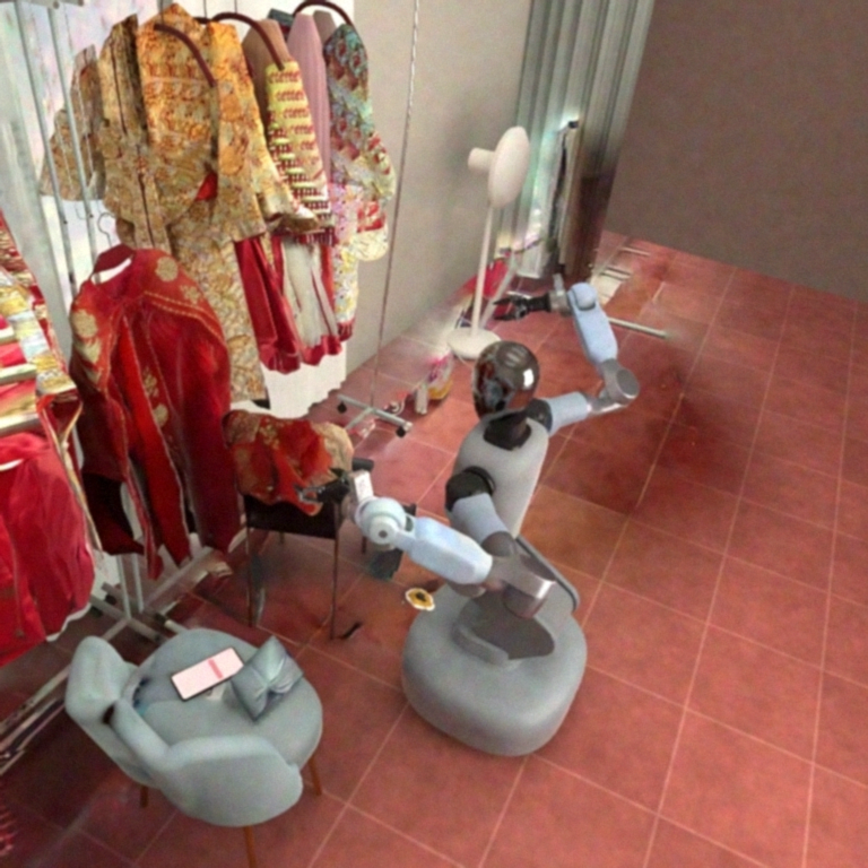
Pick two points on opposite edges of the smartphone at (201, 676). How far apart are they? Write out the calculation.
Real size ≈ 17.8 cm
Edge pixels: (175, 690), (240, 658)
Apparent size = √((240 − 175)² + (690 − 658)²) = 72 px
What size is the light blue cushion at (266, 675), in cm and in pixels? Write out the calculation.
Real size ≈ 17.1 cm
Edge pixels: (240, 702), (290, 653)
Apparent size = √((290 − 240)² + (702 − 653)²) = 70 px
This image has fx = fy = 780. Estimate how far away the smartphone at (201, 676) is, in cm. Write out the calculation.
Distance from the camera = focal length × real size ÷ apparent size = 780 × 17.8 ÷ 72 = 192.8 cm
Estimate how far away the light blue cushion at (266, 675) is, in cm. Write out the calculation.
Distance from the camera = focal length × real size ÷ apparent size = 780 × 17.1 ÷ 70 = 190.5 cm
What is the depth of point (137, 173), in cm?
198.7
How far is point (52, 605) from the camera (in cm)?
176.0
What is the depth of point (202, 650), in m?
2.092
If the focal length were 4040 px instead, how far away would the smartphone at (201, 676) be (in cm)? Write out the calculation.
Distance from the camera = focal length × real size ÷ apparent size = 4040 × 17.8 ÷ 72 = 998.8 cm
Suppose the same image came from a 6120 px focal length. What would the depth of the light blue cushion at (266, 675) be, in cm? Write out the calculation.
Distance from the camera = focal length × real size ÷ apparent size = 6120 × 17.1 ÷ 70 = 1495.0 cm
